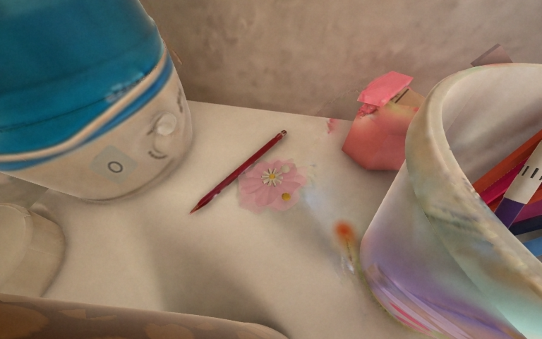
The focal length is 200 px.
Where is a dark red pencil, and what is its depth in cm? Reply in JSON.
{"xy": [239, 169], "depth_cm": 23.5}
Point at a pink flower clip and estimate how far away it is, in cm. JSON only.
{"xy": [280, 191], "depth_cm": 21.7}
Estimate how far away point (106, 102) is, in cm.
14.3
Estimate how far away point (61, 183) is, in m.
0.168
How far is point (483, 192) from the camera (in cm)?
13.9
